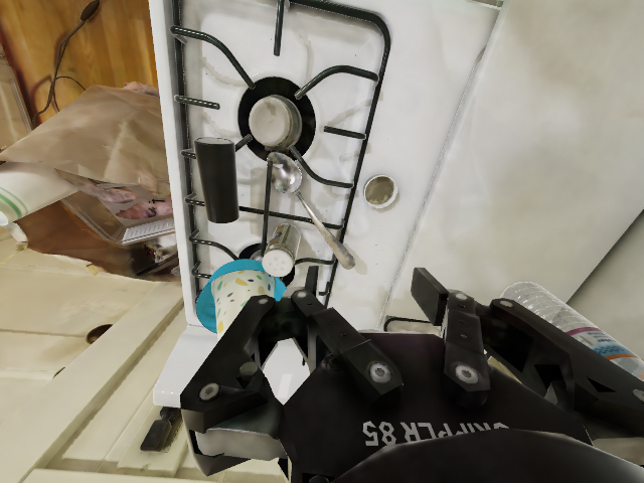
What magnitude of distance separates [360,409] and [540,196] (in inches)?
15.01

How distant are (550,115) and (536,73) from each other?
5.0 cm

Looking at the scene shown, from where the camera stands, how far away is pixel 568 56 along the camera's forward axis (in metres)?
0.237

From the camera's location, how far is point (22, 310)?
0.659 metres

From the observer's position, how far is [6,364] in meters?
0.514

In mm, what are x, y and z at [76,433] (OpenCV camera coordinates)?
(-368, 288, 341)

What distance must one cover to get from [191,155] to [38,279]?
0.992 metres

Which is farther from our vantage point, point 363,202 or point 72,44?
point 72,44

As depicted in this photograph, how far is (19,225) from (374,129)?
1.951ft

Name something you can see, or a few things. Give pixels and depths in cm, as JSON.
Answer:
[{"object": "shaker jar", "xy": [289, 240], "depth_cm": 31.0}, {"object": "brown paper bag", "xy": [88, 139], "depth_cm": 37.5}, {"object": "metal spoon", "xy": [286, 176], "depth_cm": 32.2}, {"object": "small white cylinder", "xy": [383, 194], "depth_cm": 31.4}, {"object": "black stove grate", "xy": [375, 76], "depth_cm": 23.5}, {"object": "blue bowl", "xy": [206, 317], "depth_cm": 31.4}]

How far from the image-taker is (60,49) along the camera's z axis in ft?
3.213

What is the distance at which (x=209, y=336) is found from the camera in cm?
41.2

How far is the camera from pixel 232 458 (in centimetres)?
6.9

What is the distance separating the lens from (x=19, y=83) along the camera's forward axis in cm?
103.2

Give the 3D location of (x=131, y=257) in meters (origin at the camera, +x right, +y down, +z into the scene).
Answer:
(-0.439, 0.036, 0.522)

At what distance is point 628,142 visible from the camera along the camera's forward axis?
0.271 meters

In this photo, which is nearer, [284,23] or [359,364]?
[359,364]

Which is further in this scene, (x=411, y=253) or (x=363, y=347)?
(x=411, y=253)
